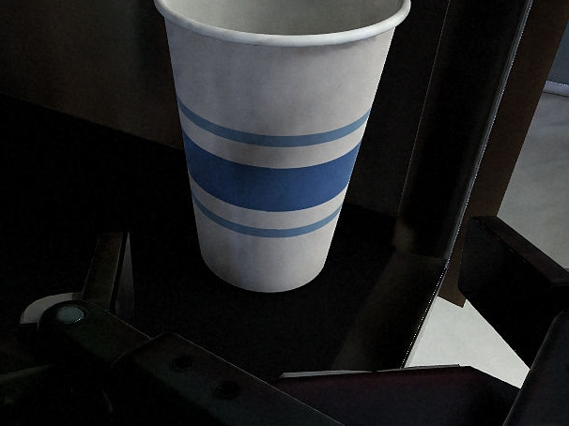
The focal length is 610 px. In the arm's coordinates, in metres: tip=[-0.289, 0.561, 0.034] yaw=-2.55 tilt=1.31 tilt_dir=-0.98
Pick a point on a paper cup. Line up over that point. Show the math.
Paper cup: at (247, 111)
Spot straight below the gripper: (271, 401)
Gap right in the image ≈ -0.008 m
Gap up in the image ≈ 0.047 m
Image right, in the arm's axes = (cos(yaw), sin(yaw)) = (cos(-2.55), sin(-2.55)) = (-0.830, -0.558)
Image up, in the arm's axes = (-sin(yaw), cos(yaw)) = (0.558, -0.830)
Move = gap right · image right + gap up · image up = -0.008 · (-0.830, -0.558) + 0.047 · (0.558, -0.830) = (0.033, -0.035) m
New position = tip + move = (-0.289, 0.561) + (0.033, -0.035) = (-0.256, 0.526) m
Length of the move = √(0.033² + (-0.035)²) = 0.048 m
Already lined up (within 0.02 m)? 0.048 ≥ 0.02, so no
